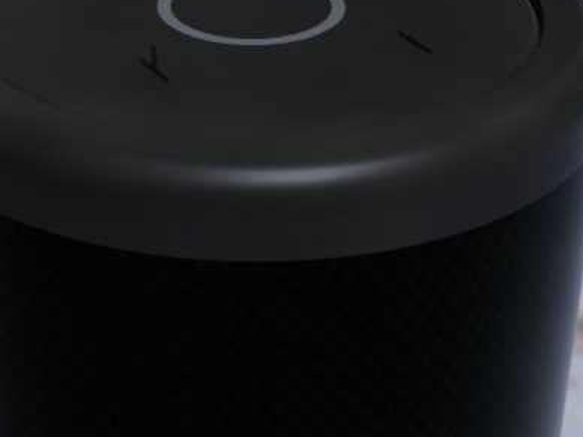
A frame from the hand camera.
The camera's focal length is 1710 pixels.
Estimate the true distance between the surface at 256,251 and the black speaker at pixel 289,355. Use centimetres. 1.2 centimetres
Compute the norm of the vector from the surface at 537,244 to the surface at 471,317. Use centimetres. 1.1 centimetres
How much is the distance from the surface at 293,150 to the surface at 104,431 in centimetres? 3.7 centimetres
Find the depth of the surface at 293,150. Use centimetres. 16.2 centimetres
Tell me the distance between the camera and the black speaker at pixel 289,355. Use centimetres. 16.7 centimetres
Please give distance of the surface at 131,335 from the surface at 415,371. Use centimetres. 2.9 centimetres
